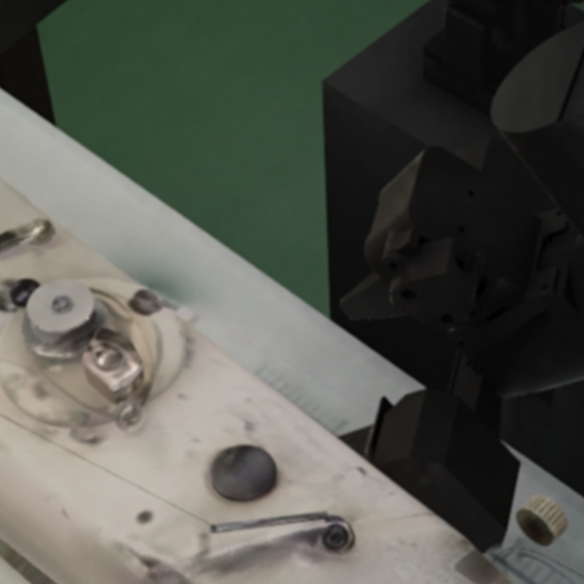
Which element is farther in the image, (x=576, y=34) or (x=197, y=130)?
(x=197, y=130)

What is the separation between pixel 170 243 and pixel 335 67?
119.2 cm

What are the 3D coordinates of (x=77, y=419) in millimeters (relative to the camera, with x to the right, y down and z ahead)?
(-68, 40, 552)

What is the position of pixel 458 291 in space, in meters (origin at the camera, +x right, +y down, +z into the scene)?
(0.061, 0.000, 0.646)

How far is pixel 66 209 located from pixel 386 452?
0.315m

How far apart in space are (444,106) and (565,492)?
10.14 inches

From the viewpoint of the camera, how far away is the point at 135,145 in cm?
199.5

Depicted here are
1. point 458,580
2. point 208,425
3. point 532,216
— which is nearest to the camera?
point 458,580

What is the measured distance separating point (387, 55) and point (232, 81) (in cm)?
108.1

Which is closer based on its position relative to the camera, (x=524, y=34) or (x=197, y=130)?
(x=524, y=34)

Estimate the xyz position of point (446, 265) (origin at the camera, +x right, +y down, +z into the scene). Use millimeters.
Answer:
(56, -9, 641)

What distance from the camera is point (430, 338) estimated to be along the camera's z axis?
3.459 feet

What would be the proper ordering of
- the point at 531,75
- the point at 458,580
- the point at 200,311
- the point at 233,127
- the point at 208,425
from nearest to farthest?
the point at 458,580
the point at 208,425
the point at 531,75
the point at 200,311
the point at 233,127

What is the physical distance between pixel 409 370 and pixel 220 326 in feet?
0.857

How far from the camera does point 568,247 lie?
679 mm

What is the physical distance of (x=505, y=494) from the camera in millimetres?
678

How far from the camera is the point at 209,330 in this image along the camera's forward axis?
85.9 cm

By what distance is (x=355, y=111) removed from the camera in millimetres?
970

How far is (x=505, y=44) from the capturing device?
3.023 feet

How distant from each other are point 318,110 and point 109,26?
298mm

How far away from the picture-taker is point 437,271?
2.106 ft

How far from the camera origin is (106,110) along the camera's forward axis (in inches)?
80.11
